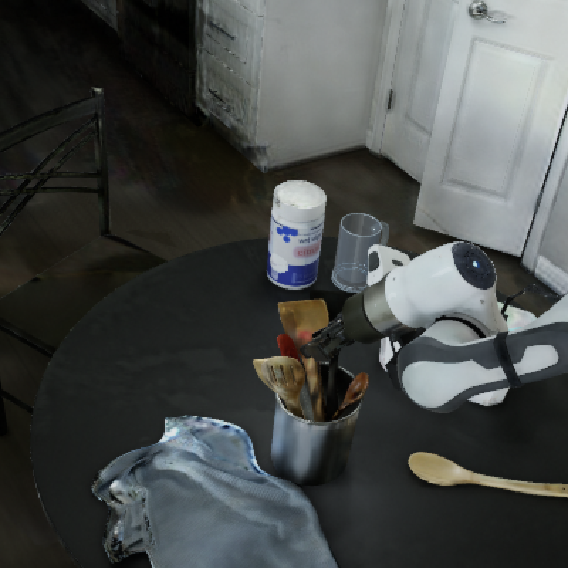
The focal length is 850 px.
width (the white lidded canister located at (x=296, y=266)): 0.11 m
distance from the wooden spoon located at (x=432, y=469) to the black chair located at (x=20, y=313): 1.15 m
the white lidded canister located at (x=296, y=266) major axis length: 0.23 m
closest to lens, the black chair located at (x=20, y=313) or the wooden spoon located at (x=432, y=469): The wooden spoon
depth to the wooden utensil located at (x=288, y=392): 1.30 m
